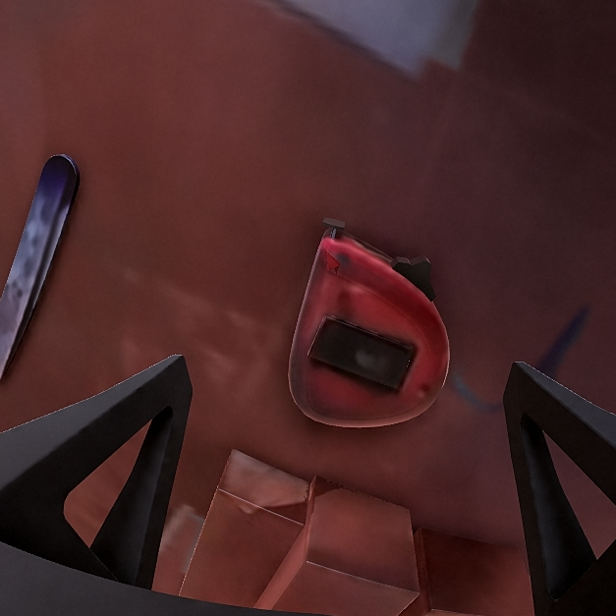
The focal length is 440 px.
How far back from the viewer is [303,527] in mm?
181

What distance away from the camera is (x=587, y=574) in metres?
0.062

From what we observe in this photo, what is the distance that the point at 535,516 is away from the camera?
0.288ft

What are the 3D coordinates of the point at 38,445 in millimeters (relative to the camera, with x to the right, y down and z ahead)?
(-46, 24, 64)

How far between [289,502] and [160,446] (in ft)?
0.336

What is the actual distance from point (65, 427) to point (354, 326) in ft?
0.308

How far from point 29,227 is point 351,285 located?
0.149 m

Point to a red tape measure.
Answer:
(352, 333)

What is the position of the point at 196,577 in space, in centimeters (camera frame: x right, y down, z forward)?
(-6.2, 14.5, 20.5)

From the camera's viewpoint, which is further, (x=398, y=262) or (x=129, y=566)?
(x=398, y=262)

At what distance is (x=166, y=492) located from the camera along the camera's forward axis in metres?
0.105

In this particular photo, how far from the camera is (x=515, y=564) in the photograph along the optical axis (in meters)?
0.203

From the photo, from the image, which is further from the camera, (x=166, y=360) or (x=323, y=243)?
(x=323, y=243)

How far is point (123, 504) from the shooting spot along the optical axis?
0.097m

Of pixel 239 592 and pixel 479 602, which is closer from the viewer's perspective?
pixel 479 602

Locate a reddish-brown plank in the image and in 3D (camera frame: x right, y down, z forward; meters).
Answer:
(268,502), at (-0.018, 0.086, 0.184)

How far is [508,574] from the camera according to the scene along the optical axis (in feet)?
0.639

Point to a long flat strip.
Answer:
(31, 271)

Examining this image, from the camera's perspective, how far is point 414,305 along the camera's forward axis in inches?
5.58

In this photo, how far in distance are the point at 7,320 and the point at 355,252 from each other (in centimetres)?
18.0
